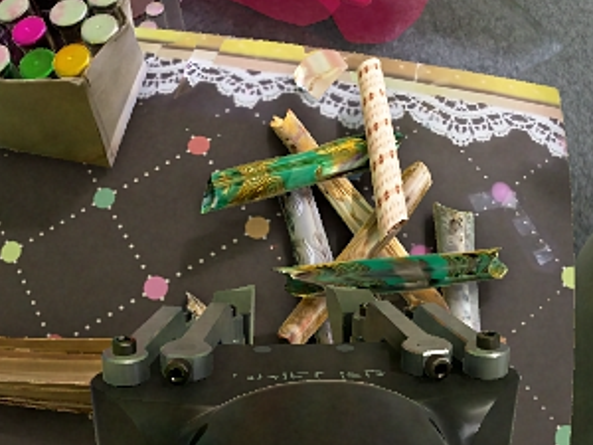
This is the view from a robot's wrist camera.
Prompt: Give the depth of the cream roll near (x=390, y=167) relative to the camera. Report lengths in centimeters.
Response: about 30.1cm

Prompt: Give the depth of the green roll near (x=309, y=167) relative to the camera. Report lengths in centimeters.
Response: about 31.3cm

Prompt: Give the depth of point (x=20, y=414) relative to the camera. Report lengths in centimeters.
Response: about 28.7cm

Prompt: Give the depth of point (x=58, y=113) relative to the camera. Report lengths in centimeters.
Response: about 30.2cm

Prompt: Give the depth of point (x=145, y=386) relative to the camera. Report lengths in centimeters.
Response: about 11.4cm

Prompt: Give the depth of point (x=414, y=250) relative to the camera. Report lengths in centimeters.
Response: about 33.4cm

